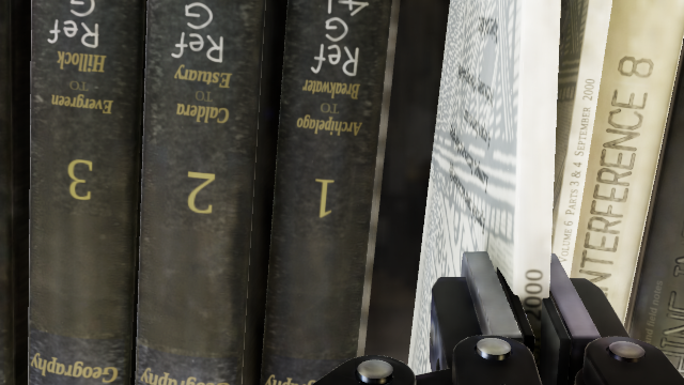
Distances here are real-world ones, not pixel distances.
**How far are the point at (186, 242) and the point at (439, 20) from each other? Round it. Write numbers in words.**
twenty-eight centimetres

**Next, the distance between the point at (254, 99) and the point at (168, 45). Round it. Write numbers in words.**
four centimetres

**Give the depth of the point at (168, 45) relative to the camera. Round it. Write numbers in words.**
thirty centimetres

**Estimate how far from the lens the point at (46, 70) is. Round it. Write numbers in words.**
thirty-one centimetres

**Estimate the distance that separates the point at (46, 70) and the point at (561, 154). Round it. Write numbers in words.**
twenty centimetres

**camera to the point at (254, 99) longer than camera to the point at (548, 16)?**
yes

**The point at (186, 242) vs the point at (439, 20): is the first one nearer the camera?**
yes

